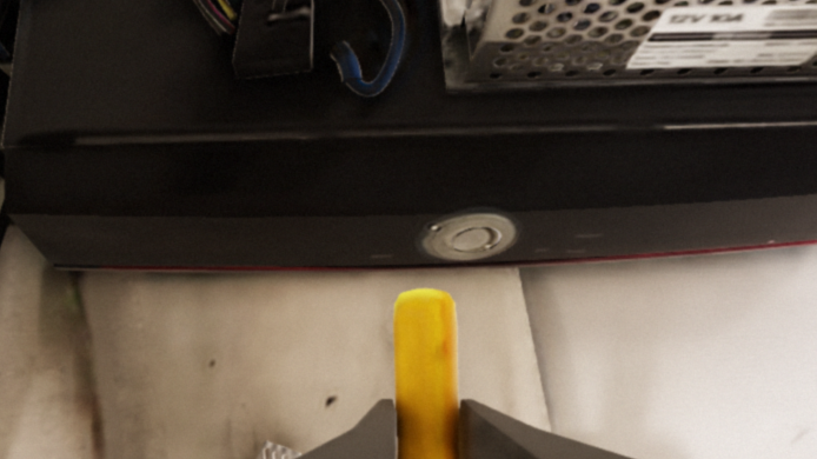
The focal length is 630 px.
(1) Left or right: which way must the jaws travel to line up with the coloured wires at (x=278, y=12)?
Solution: Left, no doubt.
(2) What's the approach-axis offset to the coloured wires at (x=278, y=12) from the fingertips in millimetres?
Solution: That'd be 62 mm.
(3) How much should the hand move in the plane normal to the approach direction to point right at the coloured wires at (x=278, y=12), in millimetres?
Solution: It's 37 mm left and 90 mm up.
